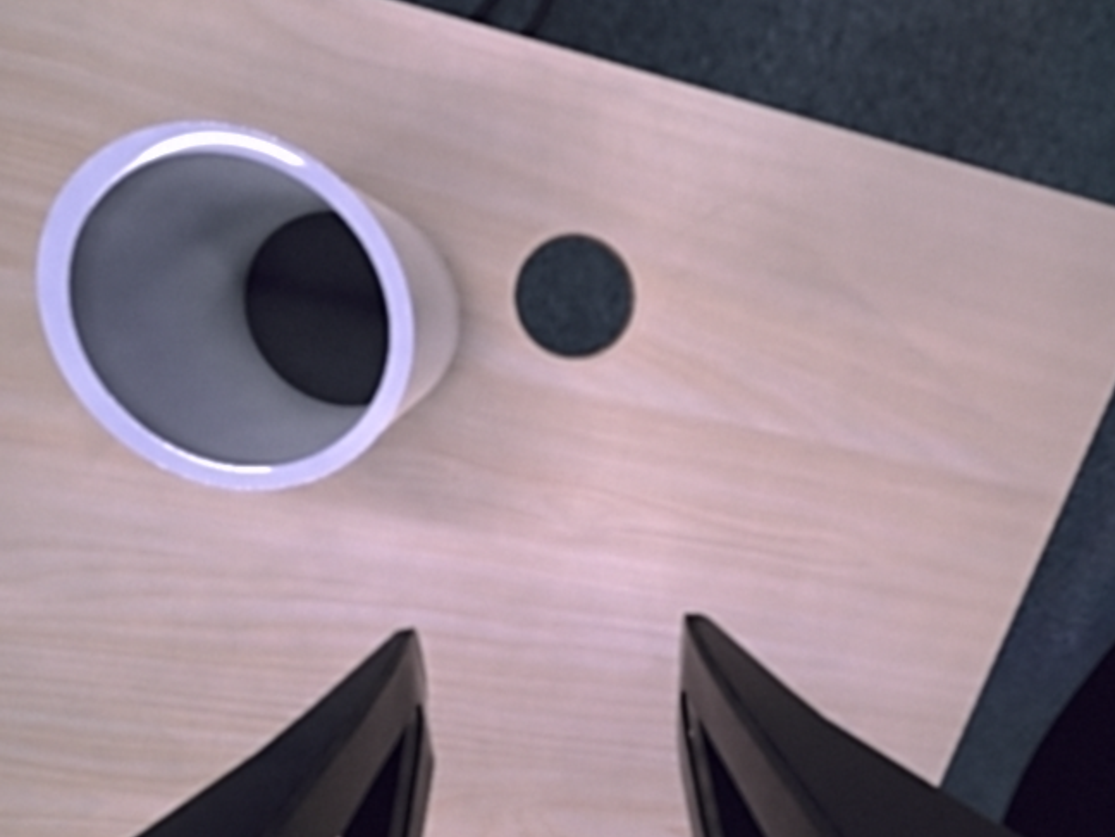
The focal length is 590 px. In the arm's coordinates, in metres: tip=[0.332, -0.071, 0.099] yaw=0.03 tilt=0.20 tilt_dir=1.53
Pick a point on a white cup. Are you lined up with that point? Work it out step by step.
White cup: pixel (203, 241)
Spot straight below the gripper: (544, 437)
Gap right in the picture ≈ -0.102 m
Gap up in the picture ≈ 0.077 m
Picture right, in the arm's axes = (cos(yaw), sin(yaw)) = (cos(0.03), sin(0.03)) = (1.000, 0.030)
Picture up, in the arm's axes = (-sin(yaw), cos(yaw)) = (-0.030, 1.000)
Move = gap right · picture right + gap up · picture up = -0.102 · (1.000, 0.030) + 0.077 · (-0.030, 1.000) = (-0.104, 0.074) m
Goal = tip + move = (0.332, -0.071) + (-0.104, 0.074) = (0.228, 0.003) m
Length of the move = √((-0.104)² + 0.074²) = 0.128 m
Lined up (within 0.02 m)? 0.128 ≥ 0.02, so no
